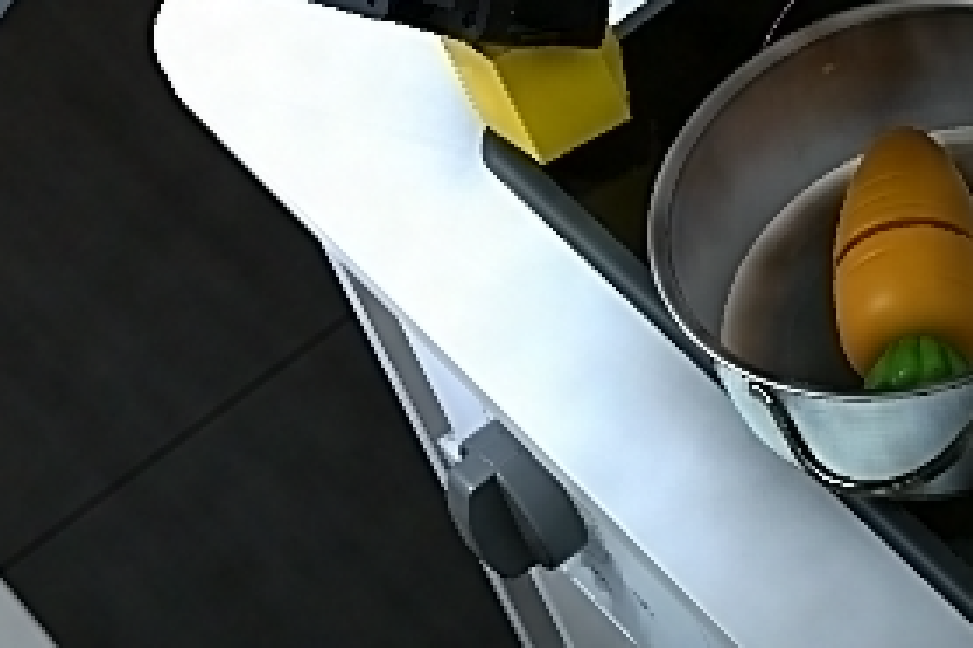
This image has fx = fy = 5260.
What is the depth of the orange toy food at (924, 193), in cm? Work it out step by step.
Actual span ≈ 3.0 cm
Edge pixels: (843, 206), (969, 186)
Span in pixels = √((969 − 843)² + (206 − 186)²) = 128 px
Depth = focal length × actual span / span in pixels = 5260 × 3.0 / 128 = 123.3 cm
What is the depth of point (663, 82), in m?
1.343
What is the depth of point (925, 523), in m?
1.215
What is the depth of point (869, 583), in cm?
121.4
